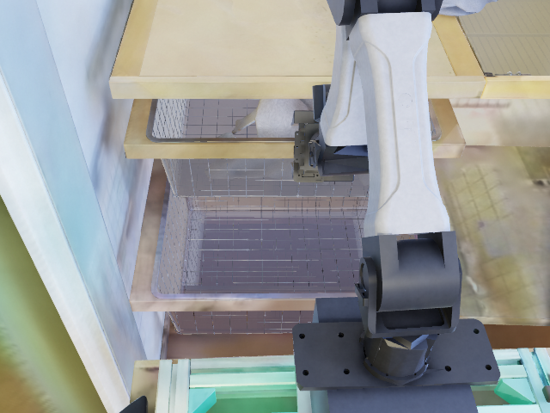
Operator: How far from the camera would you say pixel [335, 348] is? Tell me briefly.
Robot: Around 566 mm.
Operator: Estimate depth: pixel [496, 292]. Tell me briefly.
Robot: Estimated at 1253 mm.
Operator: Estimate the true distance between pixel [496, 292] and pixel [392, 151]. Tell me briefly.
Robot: Around 891 mm, point to point.
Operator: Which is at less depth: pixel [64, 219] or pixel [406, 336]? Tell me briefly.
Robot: pixel [406, 336]
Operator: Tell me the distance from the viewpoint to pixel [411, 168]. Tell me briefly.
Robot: Its depth is about 484 mm.
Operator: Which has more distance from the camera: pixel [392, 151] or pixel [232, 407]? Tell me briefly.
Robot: Farther: pixel [232, 407]
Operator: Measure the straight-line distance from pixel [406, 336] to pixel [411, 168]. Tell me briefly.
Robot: ~151 mm
